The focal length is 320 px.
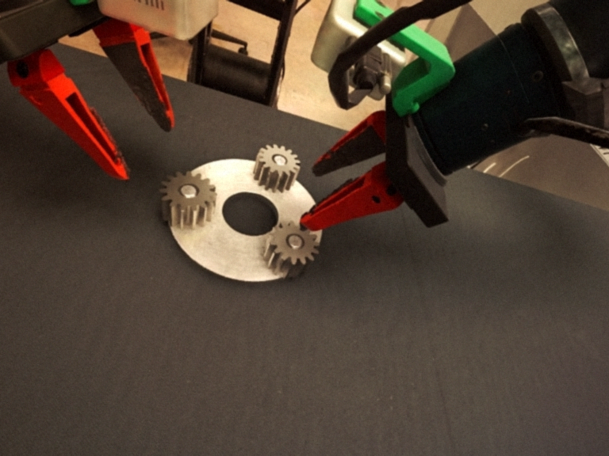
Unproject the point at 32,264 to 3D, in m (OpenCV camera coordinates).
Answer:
(-0.181, 0.024, 0.226)

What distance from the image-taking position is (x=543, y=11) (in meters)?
0.139

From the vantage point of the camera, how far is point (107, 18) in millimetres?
179

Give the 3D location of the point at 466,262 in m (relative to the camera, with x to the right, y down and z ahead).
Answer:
(0.185, 0.039, 0.356)

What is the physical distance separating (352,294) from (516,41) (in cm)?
21.1

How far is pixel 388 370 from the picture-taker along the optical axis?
0.833 ft

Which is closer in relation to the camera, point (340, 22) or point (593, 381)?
point (340, 22)

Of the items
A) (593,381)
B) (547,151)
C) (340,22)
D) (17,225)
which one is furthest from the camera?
(547,151)

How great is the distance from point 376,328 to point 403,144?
17.1cm

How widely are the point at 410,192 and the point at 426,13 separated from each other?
109 millimetres

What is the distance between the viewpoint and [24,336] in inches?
7.92

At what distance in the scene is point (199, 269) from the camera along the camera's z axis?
0.258 metres

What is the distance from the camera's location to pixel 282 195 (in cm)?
32.0

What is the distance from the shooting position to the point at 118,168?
20.3 centimetres

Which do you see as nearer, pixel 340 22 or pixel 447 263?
pixel 340 22

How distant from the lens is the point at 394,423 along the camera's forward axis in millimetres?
232

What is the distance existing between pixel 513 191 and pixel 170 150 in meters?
0.482
